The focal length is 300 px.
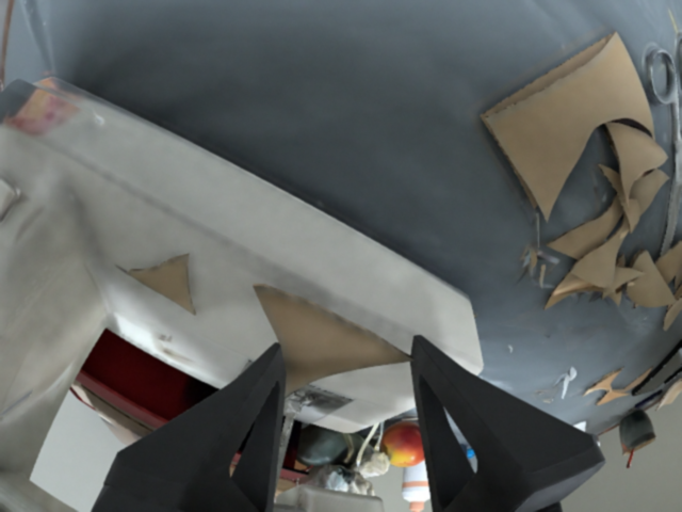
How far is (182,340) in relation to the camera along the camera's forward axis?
181mm

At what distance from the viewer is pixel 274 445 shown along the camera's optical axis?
87 mm

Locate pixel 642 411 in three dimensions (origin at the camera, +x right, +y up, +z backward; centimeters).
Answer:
(66.9, -34.4, -36.2)

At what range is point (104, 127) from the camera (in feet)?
0.39

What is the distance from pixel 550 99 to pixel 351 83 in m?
0.10

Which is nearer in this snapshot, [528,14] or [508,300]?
[528,14]

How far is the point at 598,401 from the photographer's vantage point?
0.32 m

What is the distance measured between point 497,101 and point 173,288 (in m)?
0.19

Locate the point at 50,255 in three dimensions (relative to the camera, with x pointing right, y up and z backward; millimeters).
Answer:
(-147, 0, -102)

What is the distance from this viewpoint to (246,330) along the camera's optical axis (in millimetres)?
158

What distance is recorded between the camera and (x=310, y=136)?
0.15 m

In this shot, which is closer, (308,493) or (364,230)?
(308,493)

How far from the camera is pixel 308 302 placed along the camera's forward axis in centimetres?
9.8

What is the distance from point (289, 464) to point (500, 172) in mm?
324

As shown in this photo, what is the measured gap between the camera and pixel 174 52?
4.92 inches

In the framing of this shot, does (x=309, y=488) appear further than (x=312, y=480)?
No

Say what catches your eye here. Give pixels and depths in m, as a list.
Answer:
- tan triangle offcut (310,345): 0.106 m
- large offcut (567,107): 0.109 m
- cup (633,425): 0.352 m

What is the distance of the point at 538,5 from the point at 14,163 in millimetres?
281
